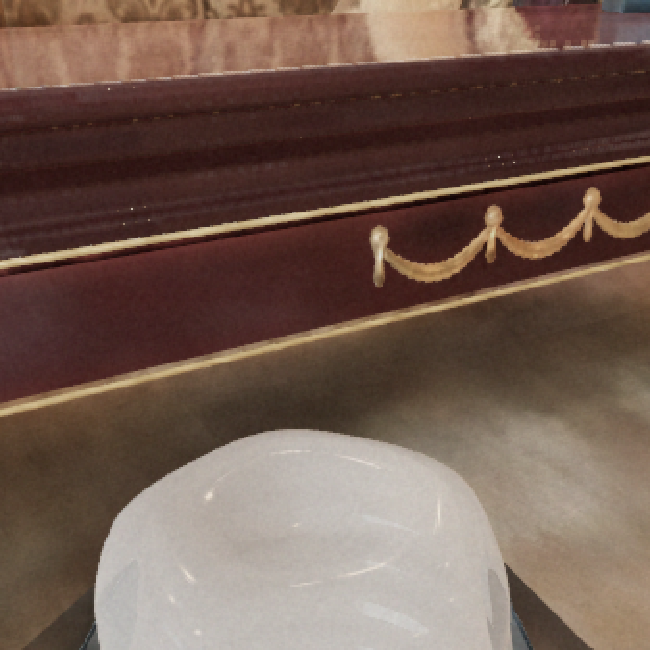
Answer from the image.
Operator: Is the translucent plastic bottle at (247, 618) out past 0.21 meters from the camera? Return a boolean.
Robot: false
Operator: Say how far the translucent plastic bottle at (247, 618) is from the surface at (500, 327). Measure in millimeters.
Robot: approx 1391 millimeters
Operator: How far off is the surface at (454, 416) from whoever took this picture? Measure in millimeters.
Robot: Maybe 1138 millimeters.
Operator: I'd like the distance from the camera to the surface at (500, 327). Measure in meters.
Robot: Looks like 1.435 meters.
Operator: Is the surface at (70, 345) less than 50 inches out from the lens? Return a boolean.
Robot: true
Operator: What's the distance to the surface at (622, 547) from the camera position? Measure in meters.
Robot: Around 0.858 meters.
